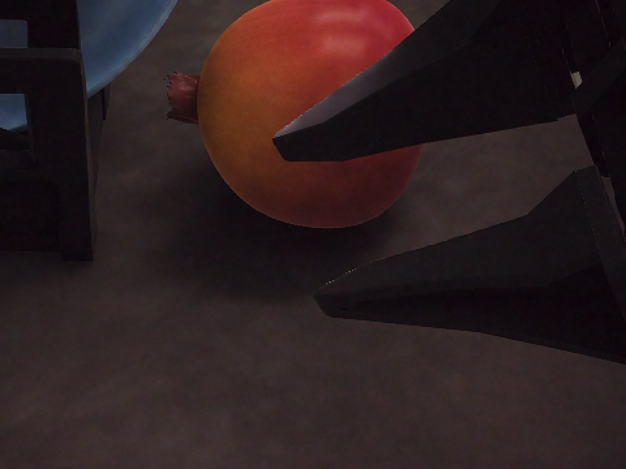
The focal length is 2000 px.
**How far does point [121, 104] lie from the point of view of this shot? [mm] Digits only.**
709

**How long would a straight line from point [359, 416] to point [487, 245] be? [mm] Digits only.**
135

**How much distance separates the camera from point [359, 416]? [mm] Digits only.**
590

**the camera and point [68, 255] less than 830 mm apart? (yes/no)**
yes

**How far off is point [487, 245] from whoever took this picture? [mm] Digits only.**
468

**For the log: distance between point [314, 451] and point [170, 226]? [mm] Digits only.**
112

**What's the camera's distance to point [163, 278]? [mm] Digits only.**
637

**Depth of point [170, 226] from the viewer? [mm] Digits only.**
657

